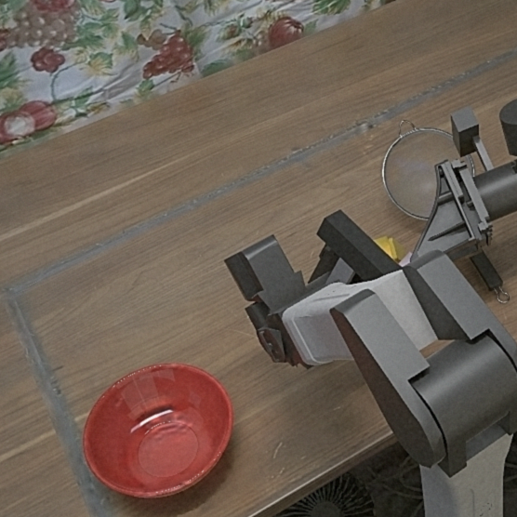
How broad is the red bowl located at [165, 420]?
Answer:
16 centimetres
